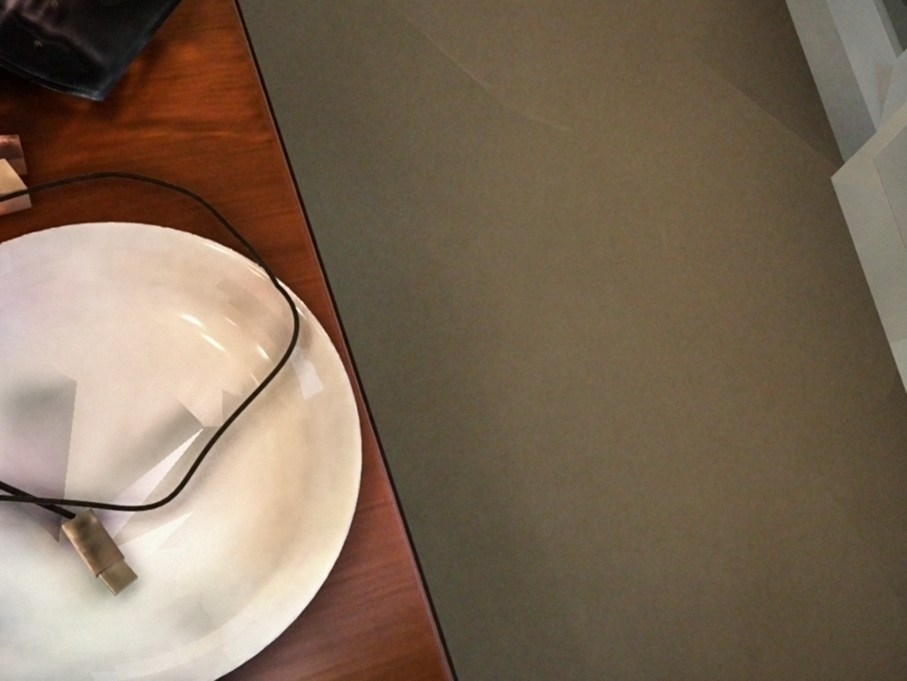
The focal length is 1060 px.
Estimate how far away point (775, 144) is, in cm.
174.5
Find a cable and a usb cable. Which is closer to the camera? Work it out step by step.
Cable: pixel (224, 221), depth ≈ 52.7 cm
Usb cable: pixel (103, 551), depth ≈ 46.2 cm
Comparison: 46.2 < 52.7
Closer to the camera: usb cable
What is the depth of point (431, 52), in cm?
165.1
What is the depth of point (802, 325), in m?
1.606
